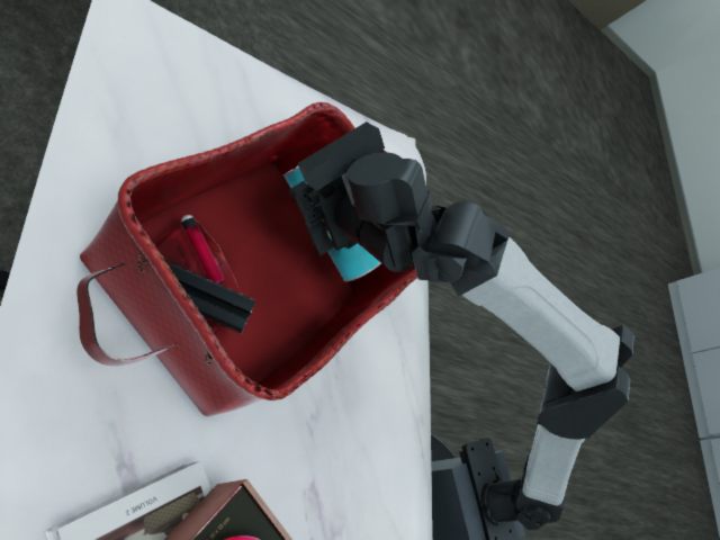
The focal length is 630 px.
Between the pink stick at pixel (x=189, y=221) and the point at (x=494, y=404), how much farther out is the latter in m?
Answer: Around 1.54 m.
What is the direct line distance between the pink stick at pixel (x=189, y=221) and the point at (x=354, y=282) in m?
Answer: Around 0.30 m.
Depth reading at the point at (x=6, y=93) in m?
Answer: Around 1.48 m.
Compute the depth of the point at (x=142, y=222) in camera coordinates. Measure in m.
Answer: Around 0.77 m.
